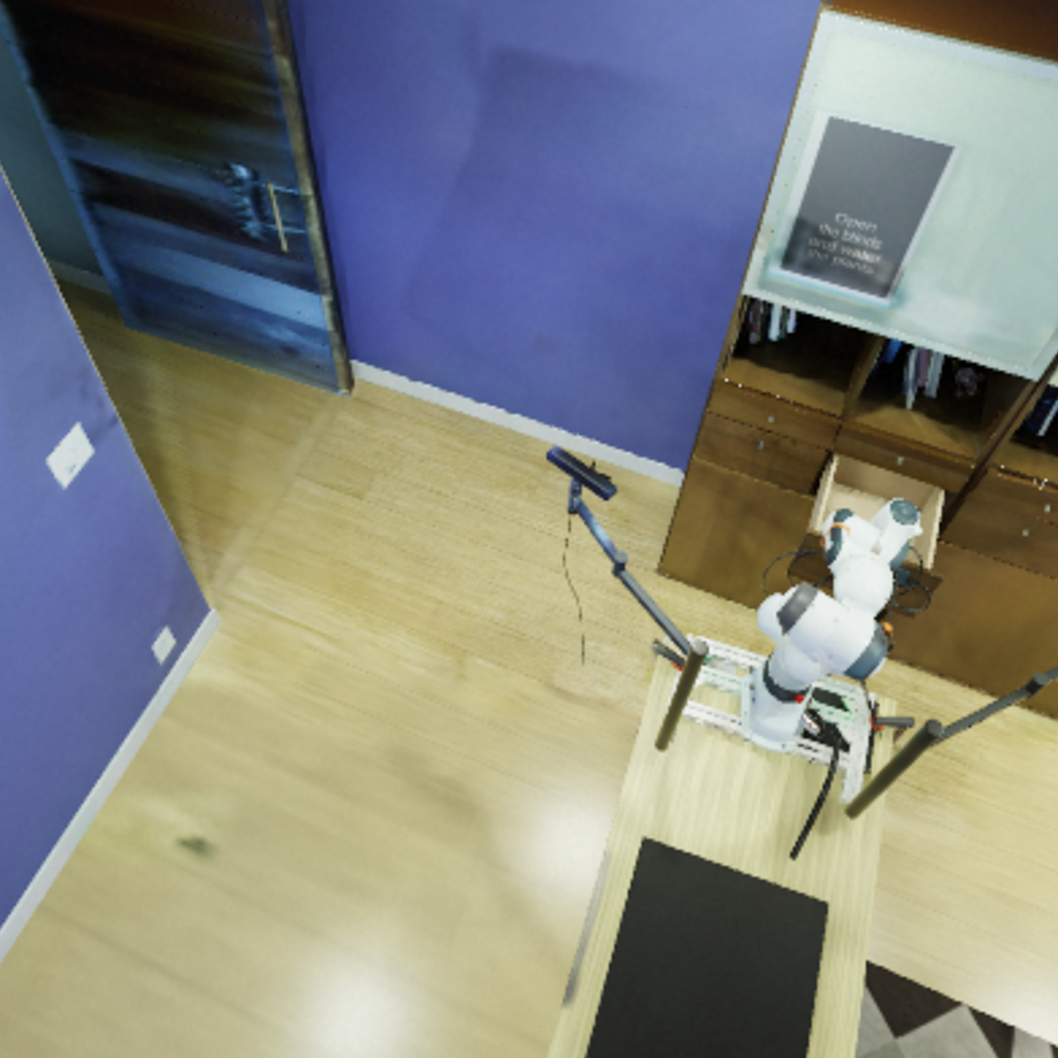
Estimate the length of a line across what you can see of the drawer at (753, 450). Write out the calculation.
Physical size ≈ 34.3 cm
Endpoints: (701, 433), (816, 472)
Apparent size = sqrt((816 - 701)^2 + (472 - 433)^2) = 121 px
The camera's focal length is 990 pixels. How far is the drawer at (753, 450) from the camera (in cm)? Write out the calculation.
Distance from the camera = focal length * physical size / apparent size = 990 * 34.3 / 121 = 280.6 cm
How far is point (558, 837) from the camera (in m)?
3.027
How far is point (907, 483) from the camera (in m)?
2.819
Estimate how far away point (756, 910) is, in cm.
216.5
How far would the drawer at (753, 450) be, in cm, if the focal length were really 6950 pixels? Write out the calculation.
Distance from the camera = focal length * physical size / apparent size = 6950 * 34.3 / 121 = 1970.1 cm
